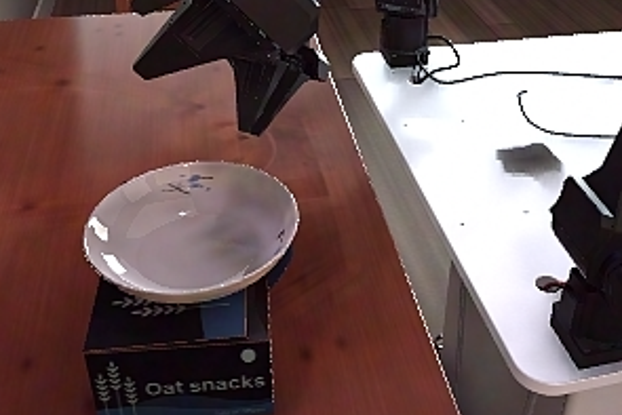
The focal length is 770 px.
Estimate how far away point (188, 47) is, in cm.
40.3
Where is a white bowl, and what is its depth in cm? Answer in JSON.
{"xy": [237, 211], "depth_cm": 71.1}
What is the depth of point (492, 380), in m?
1.182
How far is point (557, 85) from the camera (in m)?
1.160
